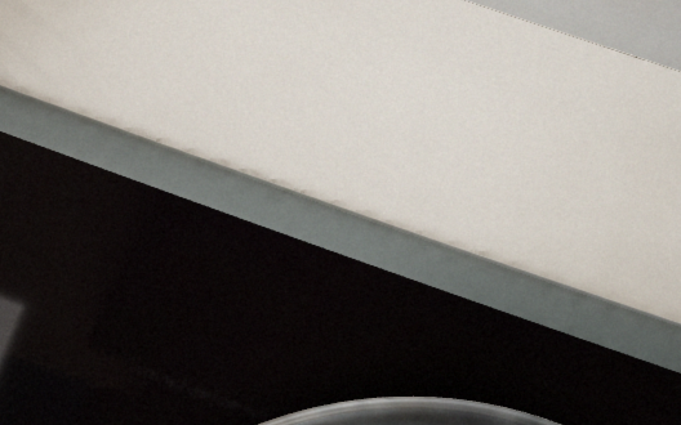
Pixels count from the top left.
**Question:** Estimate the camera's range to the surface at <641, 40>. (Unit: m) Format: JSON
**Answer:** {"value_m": 0.198}

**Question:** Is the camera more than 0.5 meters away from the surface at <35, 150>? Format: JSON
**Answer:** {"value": false}

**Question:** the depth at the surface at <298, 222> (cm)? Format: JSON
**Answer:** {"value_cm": 19.7}

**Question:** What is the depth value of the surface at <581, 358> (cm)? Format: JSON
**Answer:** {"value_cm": 19.3}

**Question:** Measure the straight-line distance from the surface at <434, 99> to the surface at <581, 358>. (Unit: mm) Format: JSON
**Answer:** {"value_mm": 43}

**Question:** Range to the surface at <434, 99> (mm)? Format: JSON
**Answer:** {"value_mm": 204}

